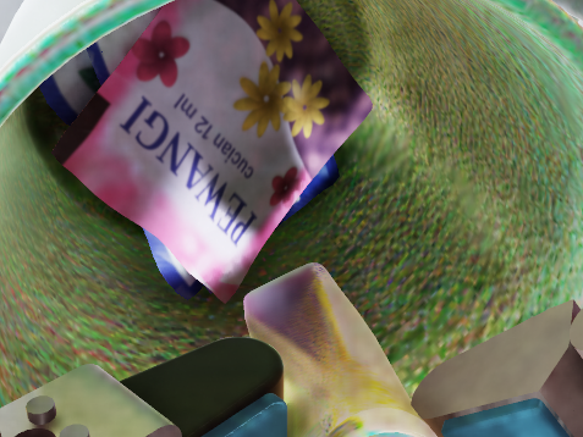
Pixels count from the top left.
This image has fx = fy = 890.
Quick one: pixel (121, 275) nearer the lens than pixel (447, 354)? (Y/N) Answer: N
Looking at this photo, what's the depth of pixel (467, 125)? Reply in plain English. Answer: 25.1 centimetres, roughly.
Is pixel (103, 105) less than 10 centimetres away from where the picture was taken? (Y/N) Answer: N
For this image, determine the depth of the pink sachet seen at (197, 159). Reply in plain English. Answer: It's 26.0 centimetres away.
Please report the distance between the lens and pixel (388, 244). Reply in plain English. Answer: Its depth is about 28.2 centimetres.
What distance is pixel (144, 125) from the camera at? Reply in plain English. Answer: It's about 24.6 centimetres away.
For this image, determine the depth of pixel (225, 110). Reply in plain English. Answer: Around 26.3 centimetres.
